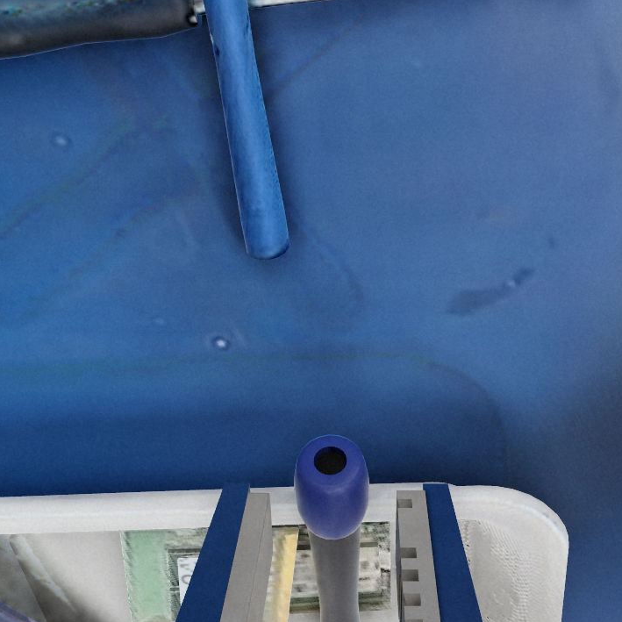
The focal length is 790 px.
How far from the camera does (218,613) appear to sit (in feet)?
0.299

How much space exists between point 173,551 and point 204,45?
89 mm

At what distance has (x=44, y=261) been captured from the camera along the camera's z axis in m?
0.130

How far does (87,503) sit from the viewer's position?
5.18 inches

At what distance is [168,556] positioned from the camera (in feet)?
0.480

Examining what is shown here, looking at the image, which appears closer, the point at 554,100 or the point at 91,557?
the point at 554,100

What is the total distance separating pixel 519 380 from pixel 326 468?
0.151 feet

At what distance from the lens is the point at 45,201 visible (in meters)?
0.123

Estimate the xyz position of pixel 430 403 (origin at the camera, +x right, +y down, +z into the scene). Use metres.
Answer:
(0.022, 0.017, 0.142)

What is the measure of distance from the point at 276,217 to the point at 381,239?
0.018 metres

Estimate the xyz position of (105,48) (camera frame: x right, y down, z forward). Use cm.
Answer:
(-2.8, -3.6, 11.0)

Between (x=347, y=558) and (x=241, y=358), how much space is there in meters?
0.038

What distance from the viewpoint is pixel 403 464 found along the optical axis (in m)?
0.150

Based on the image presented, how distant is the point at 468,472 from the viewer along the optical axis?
150 millimetres

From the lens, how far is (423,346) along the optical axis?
0.441ft

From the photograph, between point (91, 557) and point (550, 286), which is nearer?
point (550, 286)

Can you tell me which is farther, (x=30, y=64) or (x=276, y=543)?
(x=276, y=543)
